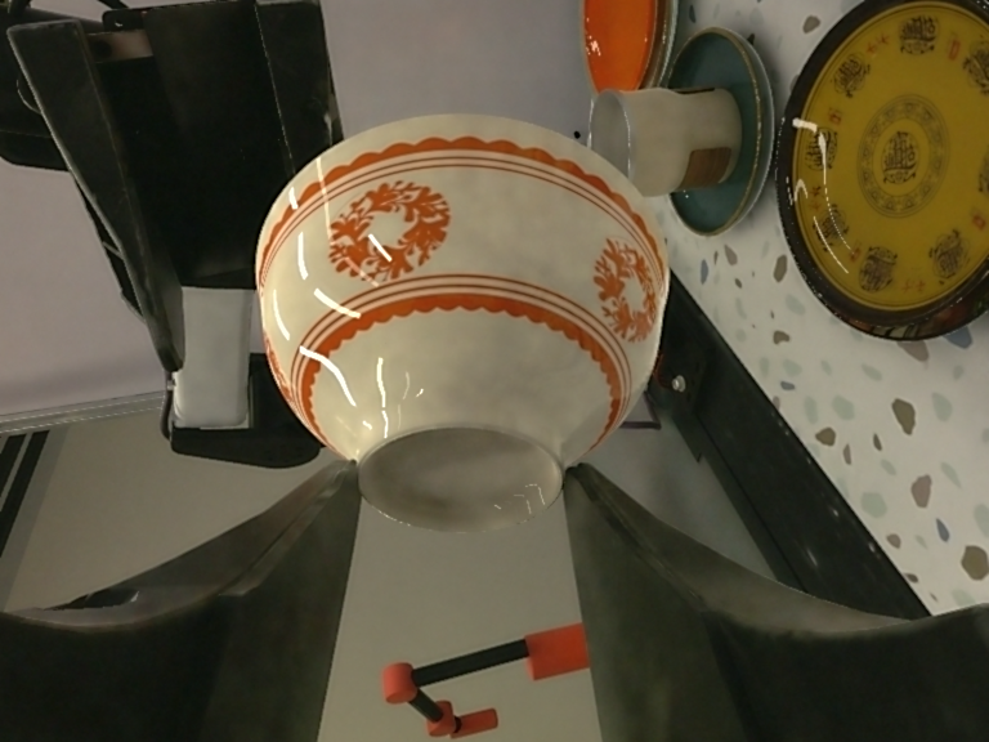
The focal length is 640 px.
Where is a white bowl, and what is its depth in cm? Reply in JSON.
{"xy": [513, 311], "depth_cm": 13.1}
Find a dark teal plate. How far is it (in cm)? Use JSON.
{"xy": [738, 76], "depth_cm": 42.4}
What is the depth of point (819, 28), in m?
0.358
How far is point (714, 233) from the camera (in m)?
0.464
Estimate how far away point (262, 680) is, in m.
0.084
